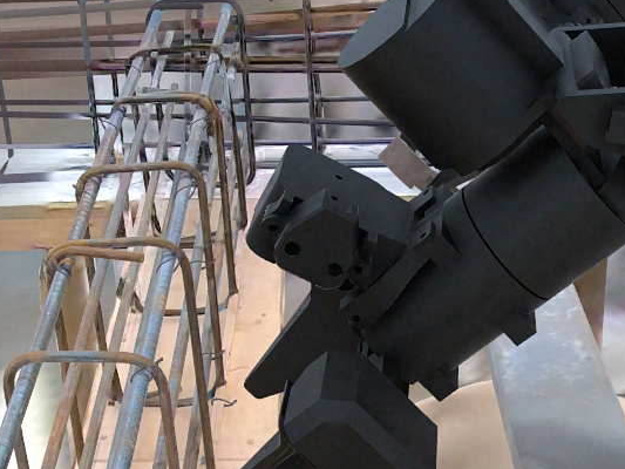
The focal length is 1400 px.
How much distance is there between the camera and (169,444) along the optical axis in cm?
96.9

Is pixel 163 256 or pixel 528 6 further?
pixel 163 256

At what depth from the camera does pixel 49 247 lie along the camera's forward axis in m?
1.807

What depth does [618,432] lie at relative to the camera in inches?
41.90

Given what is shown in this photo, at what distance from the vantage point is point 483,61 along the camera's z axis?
0.507 meters

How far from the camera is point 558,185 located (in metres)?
0.524

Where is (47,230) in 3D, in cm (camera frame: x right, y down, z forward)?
(-33.7, -0.5, 179.7)

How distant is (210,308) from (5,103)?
2.260 ft

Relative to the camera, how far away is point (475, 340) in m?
0.558

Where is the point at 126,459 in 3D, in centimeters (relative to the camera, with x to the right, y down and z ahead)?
(-11.3, 13.7, 85.7)

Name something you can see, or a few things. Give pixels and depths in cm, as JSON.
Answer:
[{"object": "dark rebar cage", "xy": [305, 12], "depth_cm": 167.3}]

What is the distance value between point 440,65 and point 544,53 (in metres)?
0.042

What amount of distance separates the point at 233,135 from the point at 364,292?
104.3 centimetres

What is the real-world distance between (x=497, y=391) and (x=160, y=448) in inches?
12.41

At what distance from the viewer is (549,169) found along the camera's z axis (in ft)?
1.728

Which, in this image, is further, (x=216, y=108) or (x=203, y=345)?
(x=216, y=108)

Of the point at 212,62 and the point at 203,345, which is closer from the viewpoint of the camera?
the point at 203,345

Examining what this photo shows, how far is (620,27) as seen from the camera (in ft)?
1.811
